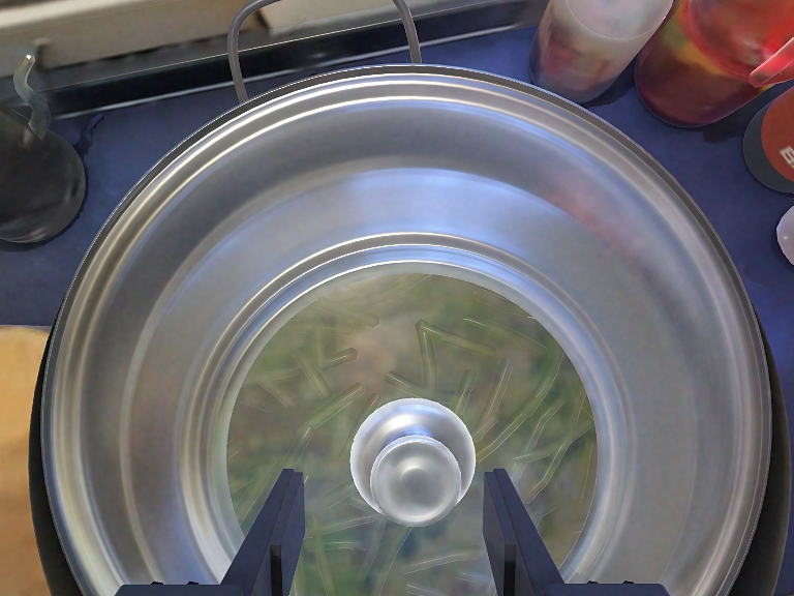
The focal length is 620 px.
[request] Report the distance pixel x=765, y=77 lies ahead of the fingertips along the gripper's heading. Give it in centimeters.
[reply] roughly 23.3 centimeters
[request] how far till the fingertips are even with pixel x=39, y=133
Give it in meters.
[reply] roughly 0.303 meters
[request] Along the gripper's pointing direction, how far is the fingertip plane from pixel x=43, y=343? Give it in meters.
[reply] roughly 0.257 meters
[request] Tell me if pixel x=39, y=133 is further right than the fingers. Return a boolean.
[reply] false
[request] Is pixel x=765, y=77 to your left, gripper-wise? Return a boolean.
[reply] false
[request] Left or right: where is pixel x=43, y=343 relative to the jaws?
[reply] left
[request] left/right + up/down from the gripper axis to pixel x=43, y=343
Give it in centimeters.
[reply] 26.2 centimeters left and 1.4 centimeters down
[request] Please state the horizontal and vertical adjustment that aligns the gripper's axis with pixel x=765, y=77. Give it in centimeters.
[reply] 24.1 centimeters right and 17.1 centimeters up
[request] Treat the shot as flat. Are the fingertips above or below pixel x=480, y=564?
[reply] above
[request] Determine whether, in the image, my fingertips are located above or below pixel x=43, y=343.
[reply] below
